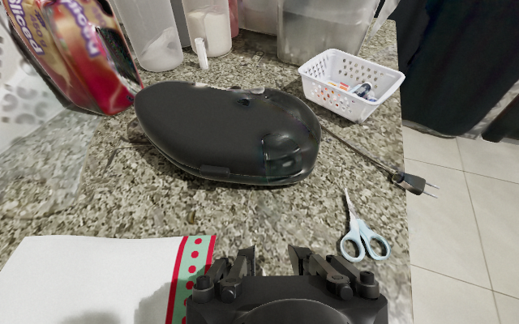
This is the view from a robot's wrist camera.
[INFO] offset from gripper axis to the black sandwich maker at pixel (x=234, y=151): 3.9cm to the left, 9.6cm up.
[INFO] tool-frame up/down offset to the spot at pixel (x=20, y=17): 27.3cm up.
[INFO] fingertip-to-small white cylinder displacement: 13.1cm to the left, 31.3cm up, 25.6cm forward.
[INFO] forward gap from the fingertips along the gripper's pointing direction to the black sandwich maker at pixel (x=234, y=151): 3.6cm.
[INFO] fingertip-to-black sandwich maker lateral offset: 3.9cm to the left.
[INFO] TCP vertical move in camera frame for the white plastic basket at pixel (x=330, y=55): Up.
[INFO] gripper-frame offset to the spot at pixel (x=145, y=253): 13.4cm to the left, 1.4cm down, 3.2cm forward.
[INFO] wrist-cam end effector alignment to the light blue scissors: 10.3cm to the right, 1.0cm up.
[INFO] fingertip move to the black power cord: 18.6cm to the right, 6.0cm up, 7.9cm forward.
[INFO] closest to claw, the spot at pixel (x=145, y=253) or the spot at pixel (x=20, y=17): The spot at pixel (x=145, y=253).
